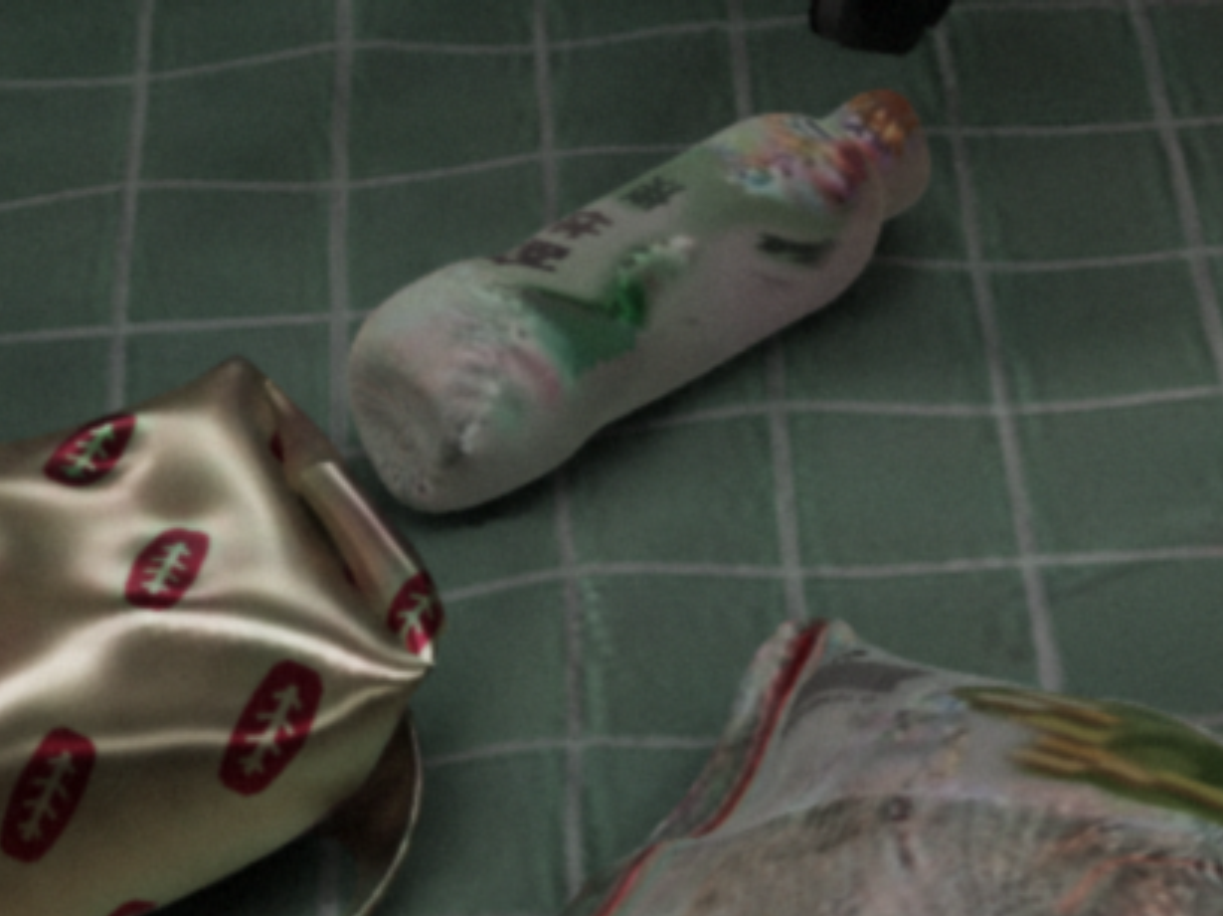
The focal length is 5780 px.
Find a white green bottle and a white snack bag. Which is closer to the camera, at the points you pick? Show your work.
White green bottle: at (556, 314), depth ≈ 95.7 cm
White snack bag: at (1161, 863), depth ≈ 78.8 cm
Compare the depths: 78.8 < 95.7
Answer: white snack bag
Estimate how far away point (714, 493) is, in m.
0.96
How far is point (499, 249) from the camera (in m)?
1.03
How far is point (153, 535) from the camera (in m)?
0.87
